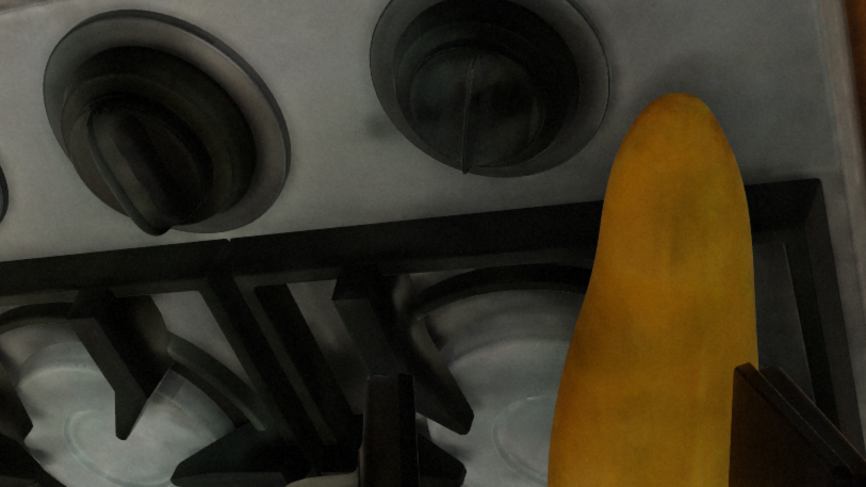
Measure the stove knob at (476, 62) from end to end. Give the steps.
Real span ≈ 3.7 cm
Edge pixels: (445, 0), (526, 160)
Span in pixels = √((526 − 445)² + (160 − 0)²) = 179 px
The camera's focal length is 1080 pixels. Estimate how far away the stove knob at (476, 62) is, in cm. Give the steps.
Depth = focal length × real span ÷ span in pixels = 1080 × 3.7 ÷ 179 = 22.3 cm
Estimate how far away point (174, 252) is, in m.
0.276
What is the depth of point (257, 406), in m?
0.306
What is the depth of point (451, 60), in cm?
20.5
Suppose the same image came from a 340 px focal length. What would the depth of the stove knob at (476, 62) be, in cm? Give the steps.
Depth = focal length × real span ÷ span in pixels = 340 × 3.7 ÷ 179 = 7.0 cm
